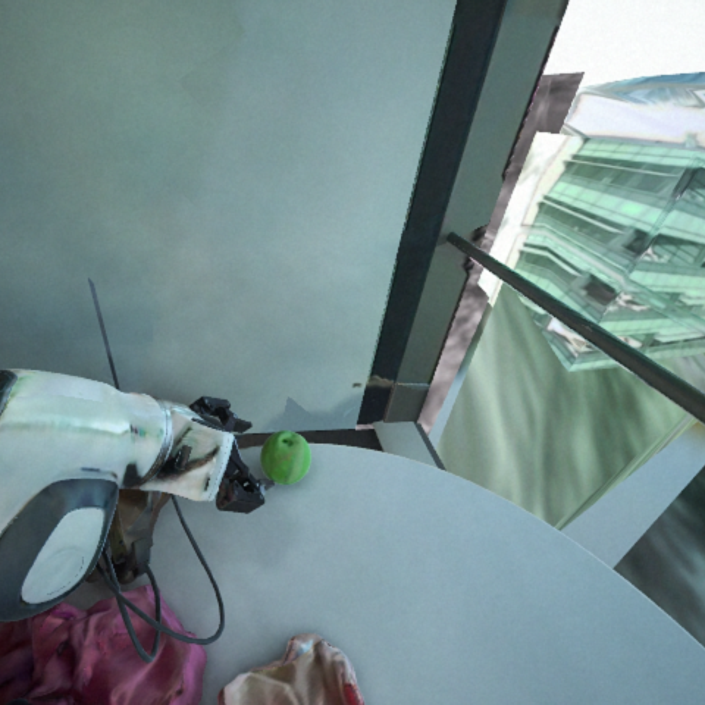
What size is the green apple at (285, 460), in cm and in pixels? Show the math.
True size ≈ 7.9 cm
Opposite edges: (285, 430), (285, 484)
Size in the image = 484 - 430 = 54 px
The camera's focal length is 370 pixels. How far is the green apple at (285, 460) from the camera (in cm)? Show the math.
Depth = focal length · true size / size in the image = 370 · 7.9 / 54 = 54.1 cm
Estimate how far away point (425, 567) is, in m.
0.500
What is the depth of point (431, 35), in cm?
93.9
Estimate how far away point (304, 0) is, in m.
0.863
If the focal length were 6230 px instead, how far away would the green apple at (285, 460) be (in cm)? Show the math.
Depth = focal length · true size / size in the image = 6230 · 7.9 / 54 = 911.4 cm
